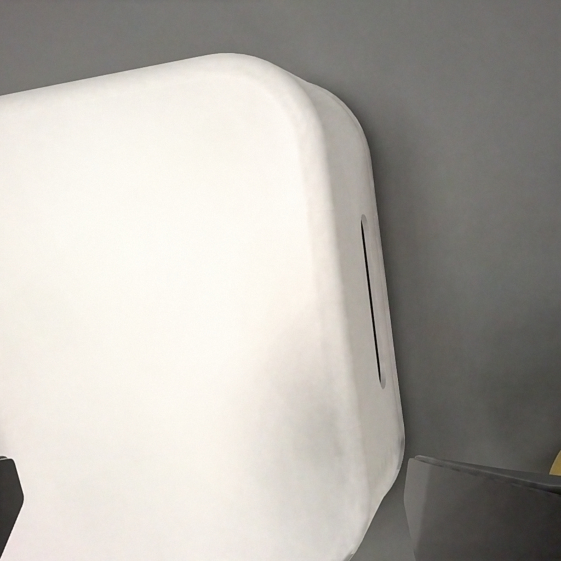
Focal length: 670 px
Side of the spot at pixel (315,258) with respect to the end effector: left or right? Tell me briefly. From what I can see, right.
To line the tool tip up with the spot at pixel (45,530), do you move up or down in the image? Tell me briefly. Needs to go down.
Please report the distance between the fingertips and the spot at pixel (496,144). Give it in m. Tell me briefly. Around 0.211 m to the spot at pixel (496,144).
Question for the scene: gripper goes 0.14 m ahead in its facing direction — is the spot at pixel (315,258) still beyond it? No.
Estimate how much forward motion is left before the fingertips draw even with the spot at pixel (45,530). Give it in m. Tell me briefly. Something like 0.069 m.
